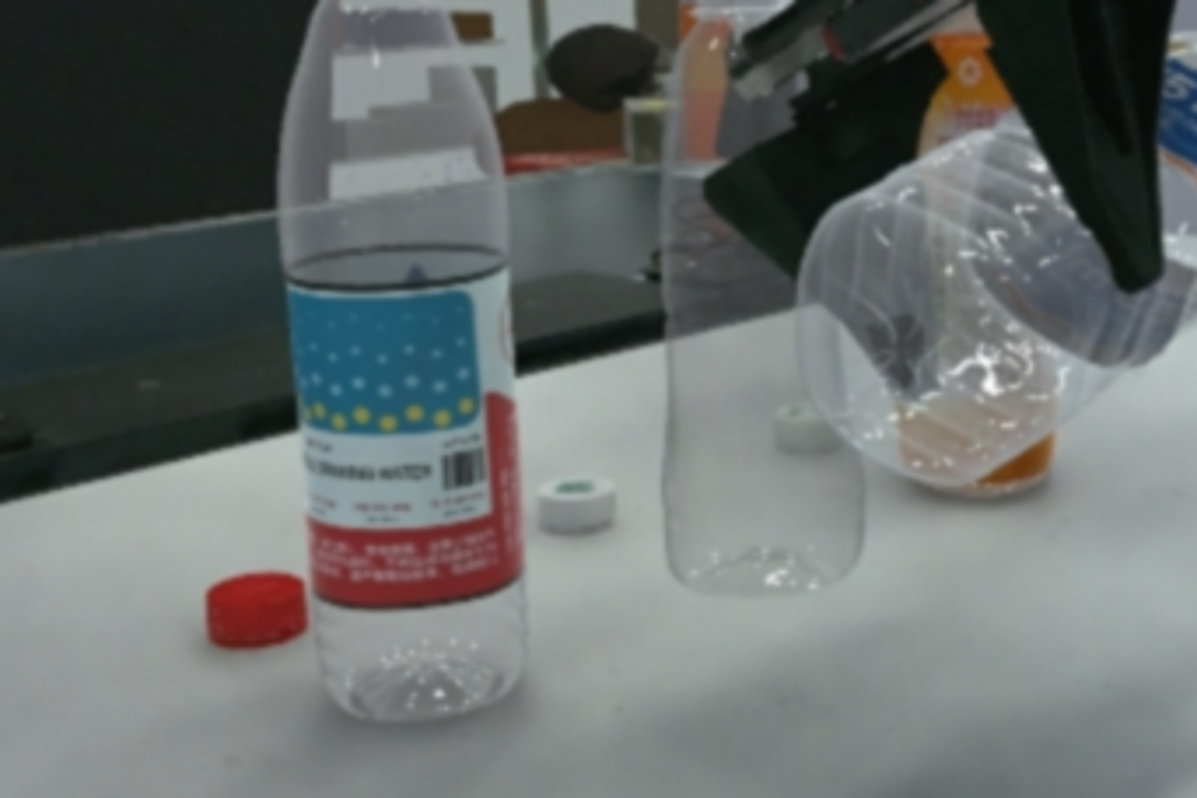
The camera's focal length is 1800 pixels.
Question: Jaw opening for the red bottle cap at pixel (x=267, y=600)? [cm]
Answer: My estimate is 3.1 cm.

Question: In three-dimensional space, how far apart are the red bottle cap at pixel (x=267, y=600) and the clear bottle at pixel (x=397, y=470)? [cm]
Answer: Close to 11.0 cm.

